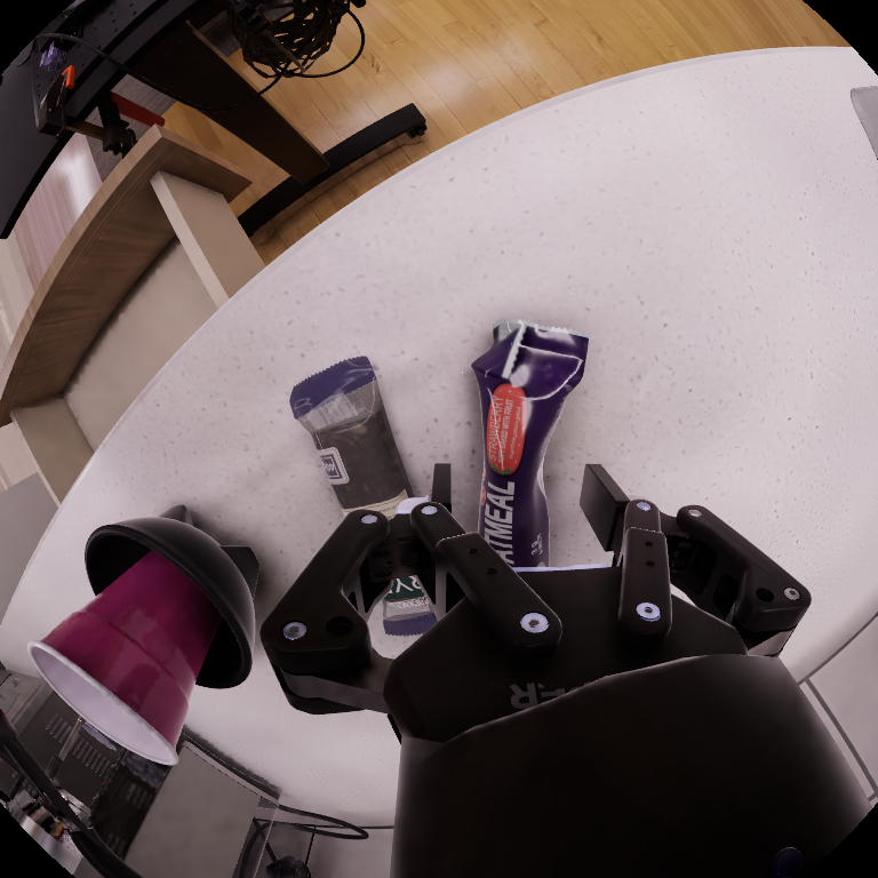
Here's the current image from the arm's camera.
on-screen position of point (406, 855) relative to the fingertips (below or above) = below
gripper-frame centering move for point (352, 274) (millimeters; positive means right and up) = -75, 89
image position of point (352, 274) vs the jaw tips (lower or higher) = higher
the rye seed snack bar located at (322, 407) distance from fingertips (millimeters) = 95
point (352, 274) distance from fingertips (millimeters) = 119
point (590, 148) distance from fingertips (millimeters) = 163
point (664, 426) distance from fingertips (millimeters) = 89
